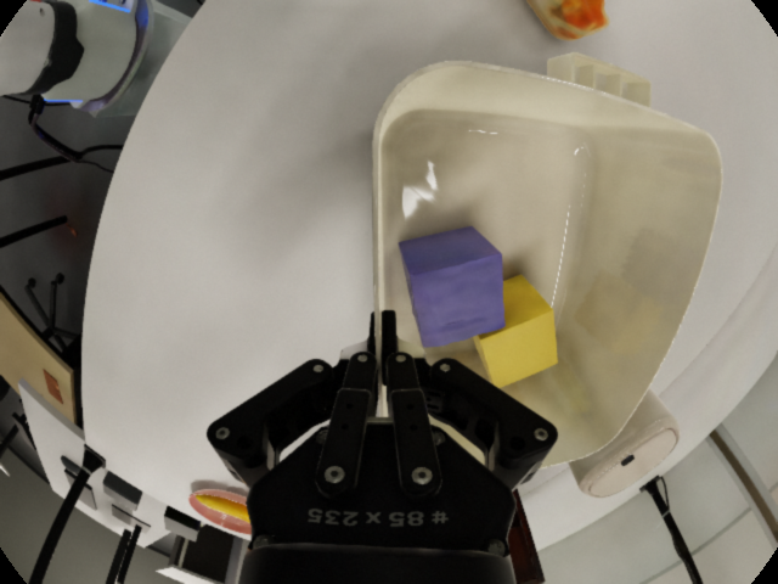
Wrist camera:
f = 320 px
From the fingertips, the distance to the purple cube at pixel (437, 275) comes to five centimetres.
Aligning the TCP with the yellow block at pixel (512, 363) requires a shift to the right.
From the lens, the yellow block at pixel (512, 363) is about twenty-four centimetres away.
